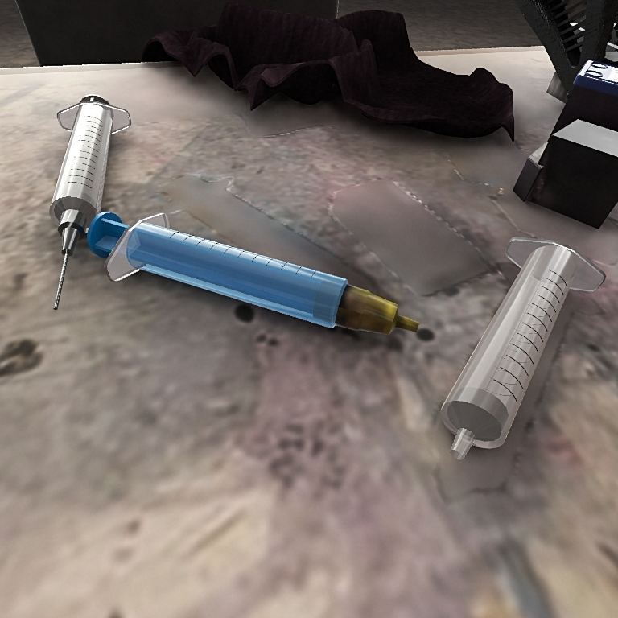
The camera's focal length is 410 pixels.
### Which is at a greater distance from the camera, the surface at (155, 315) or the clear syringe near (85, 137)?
The clear syringe near (85, 137)

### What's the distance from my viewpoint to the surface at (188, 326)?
About 120 mm

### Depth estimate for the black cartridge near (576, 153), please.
About 157 mm

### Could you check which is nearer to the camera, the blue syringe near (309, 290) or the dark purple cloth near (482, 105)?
The blue syringe

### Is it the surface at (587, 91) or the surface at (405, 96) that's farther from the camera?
The surface at (405, 96)

